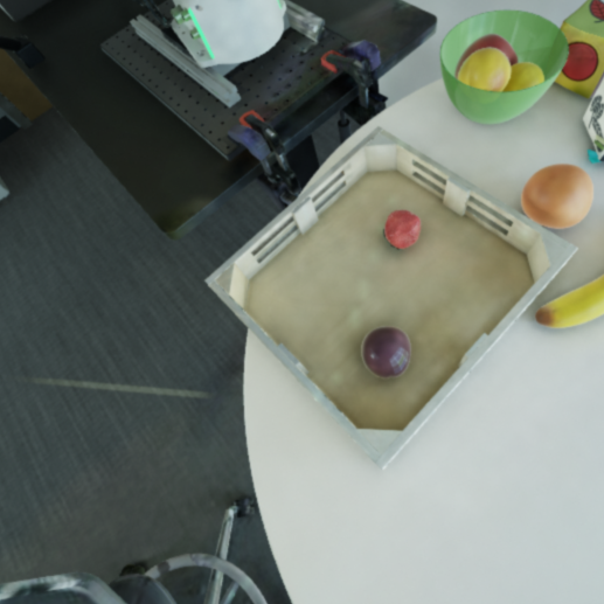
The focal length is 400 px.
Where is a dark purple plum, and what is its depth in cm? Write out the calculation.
Pixel: (384, 355)
Endpoints: (386, 326), (386, 378)
Size in pixels = 378 - 326 = 52 px
Real size ≈ 5.3 cm
Depth = focal length · real size / size in pixels = 400 · 5.3 / 52 = 40.8 cm
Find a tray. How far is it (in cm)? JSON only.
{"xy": [309, 275], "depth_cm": 50.8}
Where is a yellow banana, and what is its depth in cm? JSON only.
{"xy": [582, 302], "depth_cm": 41.0}
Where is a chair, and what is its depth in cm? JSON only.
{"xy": [101, 598], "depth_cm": 68.0}
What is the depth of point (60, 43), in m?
0.86
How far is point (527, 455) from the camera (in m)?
0.39
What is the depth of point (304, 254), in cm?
52.2
